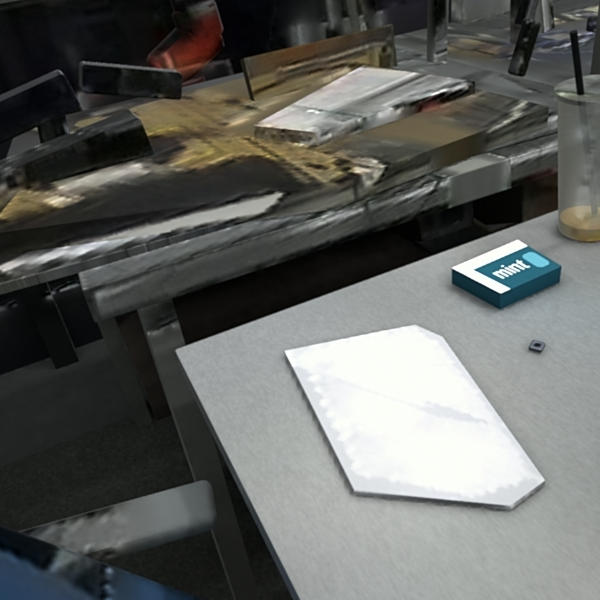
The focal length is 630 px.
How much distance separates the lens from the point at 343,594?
0.40m

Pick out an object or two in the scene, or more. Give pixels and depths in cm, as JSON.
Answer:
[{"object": "white napkin", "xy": [358, 385], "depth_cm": 55.4}, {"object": "plastic cup", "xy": [596, 186], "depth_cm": 67.0}, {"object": "small teal box", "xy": [481, 279], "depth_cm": 64.1}]

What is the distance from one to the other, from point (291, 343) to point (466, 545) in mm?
272

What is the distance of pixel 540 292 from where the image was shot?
2.114 ft

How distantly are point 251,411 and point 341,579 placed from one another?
0.18m

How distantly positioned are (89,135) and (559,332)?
678 millimetres

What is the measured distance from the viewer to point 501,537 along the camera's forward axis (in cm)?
41.5

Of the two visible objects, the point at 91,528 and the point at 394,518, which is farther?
the point at 91,528

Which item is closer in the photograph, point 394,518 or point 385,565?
point 385,565

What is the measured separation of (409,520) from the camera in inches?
17.19

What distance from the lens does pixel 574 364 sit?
54.7 cm

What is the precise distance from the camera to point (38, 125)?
907 mm

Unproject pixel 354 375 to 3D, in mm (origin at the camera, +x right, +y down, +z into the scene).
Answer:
(49, 68, 566)

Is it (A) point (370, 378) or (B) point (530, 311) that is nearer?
(A) point (370, 378)

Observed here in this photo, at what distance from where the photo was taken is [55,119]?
0.92 meters

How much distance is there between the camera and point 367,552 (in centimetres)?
42.0

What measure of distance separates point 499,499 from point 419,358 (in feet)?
0.55

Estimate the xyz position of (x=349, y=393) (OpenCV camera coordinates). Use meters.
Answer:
(0.043, 0.082, 0.546)
